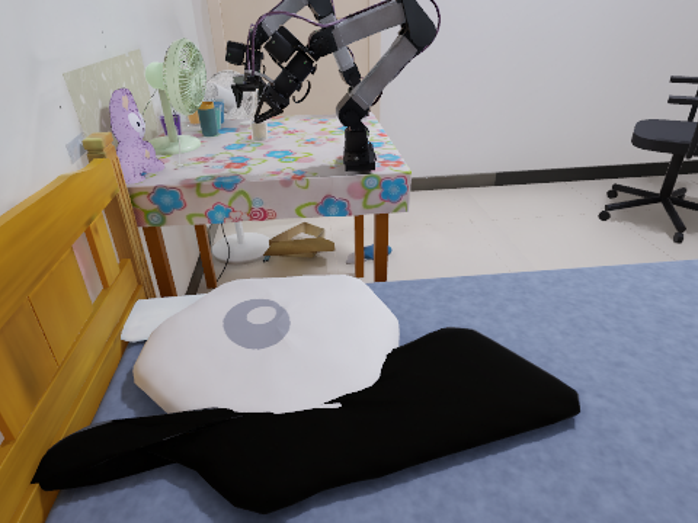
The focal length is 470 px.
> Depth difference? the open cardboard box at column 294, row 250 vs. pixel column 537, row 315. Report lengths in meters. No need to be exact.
1.0 m
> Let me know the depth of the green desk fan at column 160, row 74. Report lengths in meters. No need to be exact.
1.4 m
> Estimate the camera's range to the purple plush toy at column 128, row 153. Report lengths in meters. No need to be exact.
1.2 m
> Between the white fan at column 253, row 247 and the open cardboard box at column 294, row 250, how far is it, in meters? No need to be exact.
0.3 m
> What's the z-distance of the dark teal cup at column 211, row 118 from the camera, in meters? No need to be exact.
1.6 m
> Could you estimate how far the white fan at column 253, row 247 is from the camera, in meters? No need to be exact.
2.4 m
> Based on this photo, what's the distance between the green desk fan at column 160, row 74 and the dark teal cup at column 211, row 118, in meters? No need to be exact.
0.3 m
